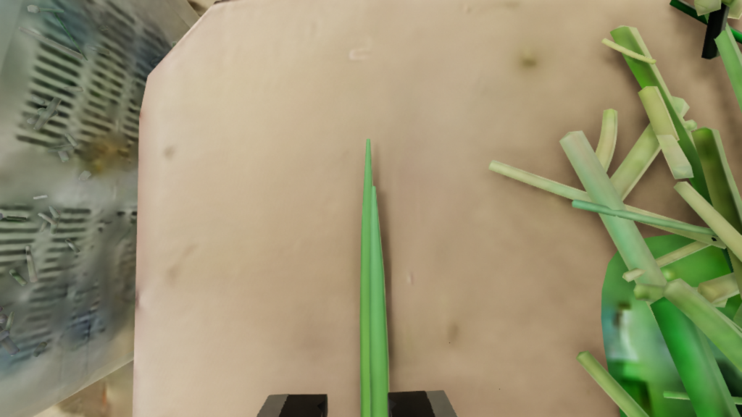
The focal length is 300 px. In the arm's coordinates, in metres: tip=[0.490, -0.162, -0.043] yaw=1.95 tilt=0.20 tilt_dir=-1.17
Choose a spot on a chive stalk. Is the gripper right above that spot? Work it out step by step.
Chive stalk: at (373, 329)
Where the gripper would land: (370, 382)
Offset right in the image ≈ 0.002 m
Offset up in the image ≈ 0.018 m
Image right, in the arm's axes = (cos(yaw), sin(yaw)) = (cos(1.95), sin(1.95)) = (-0.370, 0.929)
Image up, in the arm's axes = (-sin(yaw), cos(yaw)) = (-0.929, -0.370)
Move = offset right × image right + offset up × image up = 0.002 × (-0.370, 0.929) + 0.018 × (-0.929, -0.370) = (-0.017, -0.005) m
Target = tip + move = (0.490, -0.162) + (-0.017, -0.005) = (0.473, -0.167) m
Distance to move = √((-0.017)² + (-0.005)²) = 0.018 m
Lined up (within 0.02 m)? 0.018 < 0.02, so yes
